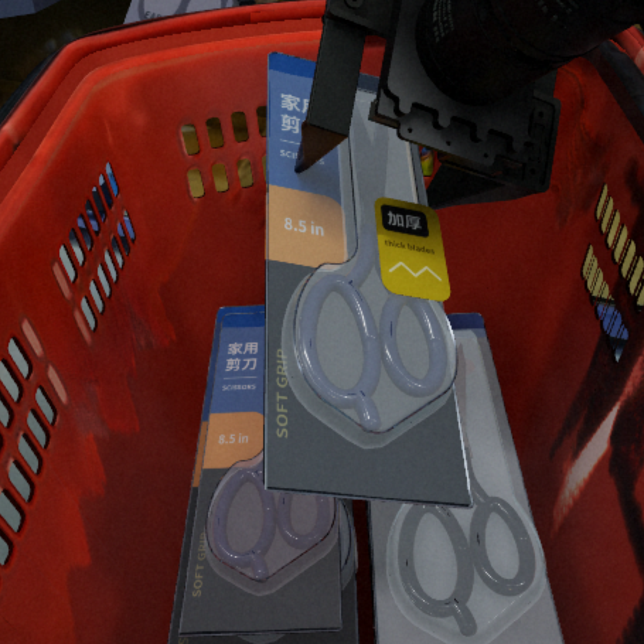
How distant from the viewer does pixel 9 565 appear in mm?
336

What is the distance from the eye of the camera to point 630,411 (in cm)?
38.8

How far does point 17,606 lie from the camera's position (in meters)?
0.34

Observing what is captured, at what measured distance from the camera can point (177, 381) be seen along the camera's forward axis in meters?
0.60

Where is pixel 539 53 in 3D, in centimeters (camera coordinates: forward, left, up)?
(29.0, -8.3, 10.2)

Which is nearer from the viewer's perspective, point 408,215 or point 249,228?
point 408,215

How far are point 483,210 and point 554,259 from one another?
0.07 meters

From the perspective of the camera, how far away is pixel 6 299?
36.0 cm

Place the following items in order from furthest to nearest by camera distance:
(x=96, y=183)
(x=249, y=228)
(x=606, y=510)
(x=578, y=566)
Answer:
(x=249, y=228), (x=96, y=183), (x=578, y=566), (x=606, y=510)

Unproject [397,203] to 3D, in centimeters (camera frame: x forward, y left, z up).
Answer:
(41.9, -4.1, 6.5)

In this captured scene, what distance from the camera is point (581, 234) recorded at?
0.48 metres

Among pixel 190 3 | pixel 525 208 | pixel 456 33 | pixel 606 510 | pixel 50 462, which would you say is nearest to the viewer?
pixel 456 33

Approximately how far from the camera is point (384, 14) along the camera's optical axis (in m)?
0.35

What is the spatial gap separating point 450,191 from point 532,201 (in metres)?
0.15

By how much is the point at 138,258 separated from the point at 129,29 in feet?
0.51

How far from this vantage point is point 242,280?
0.62m

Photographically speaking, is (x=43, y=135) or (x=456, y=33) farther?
(x=43, y=135)

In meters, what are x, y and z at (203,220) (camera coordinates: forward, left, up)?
(0.587, 0.091, 0.078)

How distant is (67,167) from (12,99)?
58 millimetres

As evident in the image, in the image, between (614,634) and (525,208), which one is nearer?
(614,634)

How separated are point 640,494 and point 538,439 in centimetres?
16.5

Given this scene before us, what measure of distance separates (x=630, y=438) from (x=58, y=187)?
33.2 cm

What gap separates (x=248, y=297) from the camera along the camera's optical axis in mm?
635
